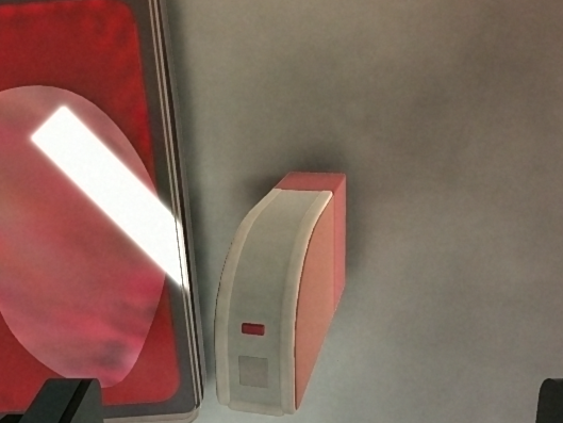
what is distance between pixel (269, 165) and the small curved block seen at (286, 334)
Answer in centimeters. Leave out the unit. 7.0
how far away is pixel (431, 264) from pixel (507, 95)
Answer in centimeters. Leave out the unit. 5.2
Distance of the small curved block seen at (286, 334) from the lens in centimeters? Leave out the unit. 11.6
